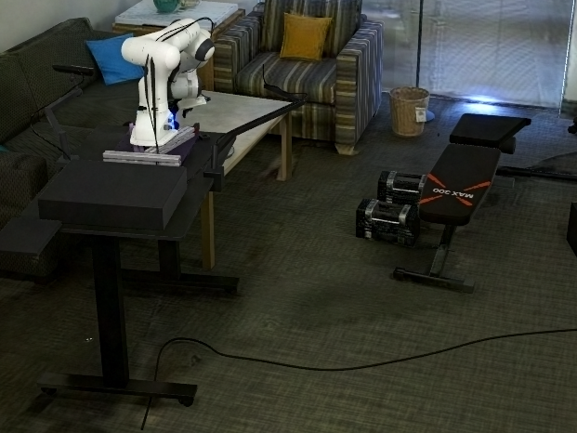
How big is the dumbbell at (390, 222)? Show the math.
Real size ≈ 32.3 cm
Edges: (355, 216), (419, 227)
Size in the image = sqrt((419 - 355)^2 + (227 - 216)^2) = 65 px
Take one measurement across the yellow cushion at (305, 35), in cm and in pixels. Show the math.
Real size ≈ 24.8 cm
Edges: (303, 57), (307, 16)
Size in the image = sqrt((307 - 303)^2 + (57 - 16)^2) = 41 px
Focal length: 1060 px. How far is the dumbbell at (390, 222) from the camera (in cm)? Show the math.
Distance = focal length * real size / size in the image = 1060 * 32.3 / 65 = 526.7 cm
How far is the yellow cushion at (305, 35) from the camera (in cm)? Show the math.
Distance = focal length * real size / size in the image = 1060 * 24.8 / 41 = 641.2 cm
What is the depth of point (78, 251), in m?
5.08
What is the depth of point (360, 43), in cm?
614.5
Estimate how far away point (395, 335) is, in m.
4.51
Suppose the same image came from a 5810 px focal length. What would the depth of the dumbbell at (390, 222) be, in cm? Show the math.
Distance = focal length * real size / size in the image = 5810 * 32.3 / 65 = 2887.1 cm
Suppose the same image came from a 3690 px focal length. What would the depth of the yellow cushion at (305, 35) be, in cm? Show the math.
Distance = focal length * real size / size in the image = 3690 * 24.8 / 41 = 2232.0 cm
